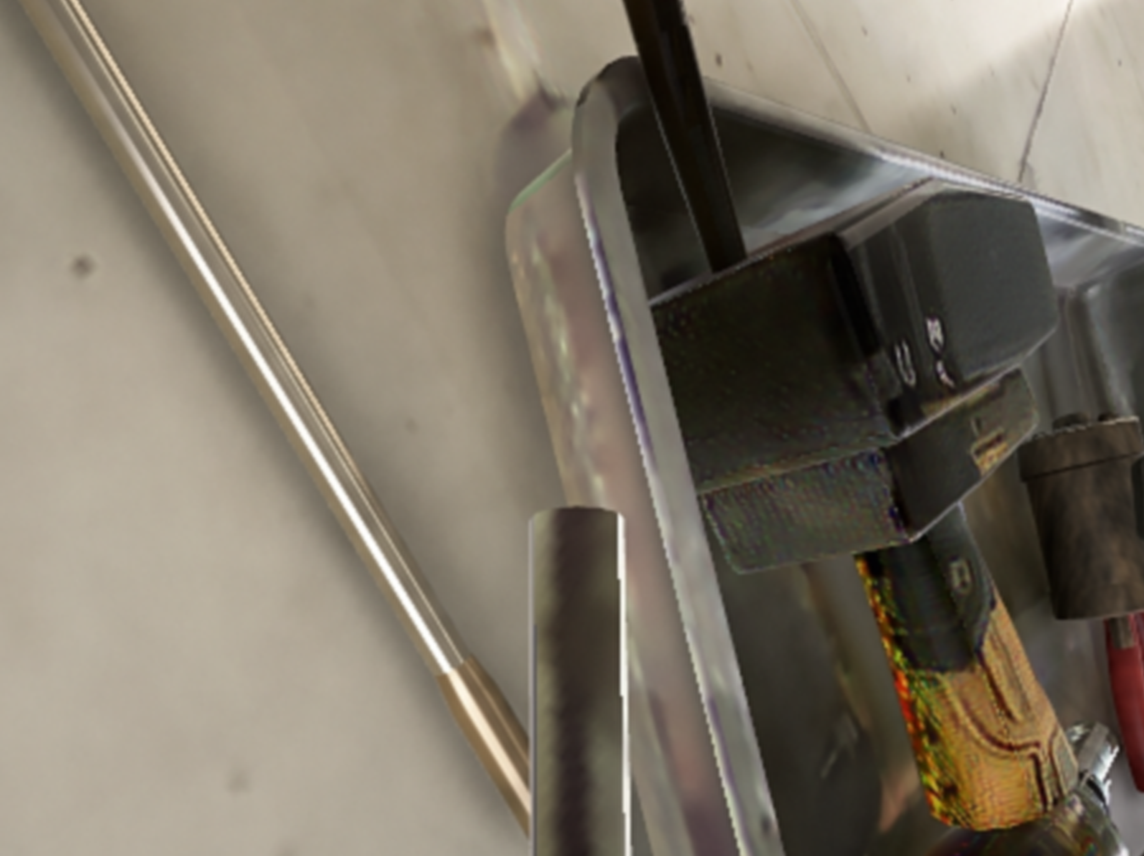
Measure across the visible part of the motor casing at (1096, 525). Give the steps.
Real size ≈ 10.7 cm
Opposite edges: (1071, 414), (1124, 647)
Size in pixels = √((1124 − 1071)² + (647 − 414)²) = 239 px
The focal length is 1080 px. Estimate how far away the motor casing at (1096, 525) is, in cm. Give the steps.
Depth = focal length × real size ÷ size in pixels = 1080 × 10.7 ÷ 239 = 48.4 cm
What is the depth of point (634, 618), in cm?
26.0
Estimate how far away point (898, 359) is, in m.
0.25
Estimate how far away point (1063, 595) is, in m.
0.48
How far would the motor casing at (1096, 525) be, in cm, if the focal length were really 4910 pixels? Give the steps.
Depth = focal length × real size ÷ size in pixels = 4910 × 10.7 ÷ 239 = 219.8 cm
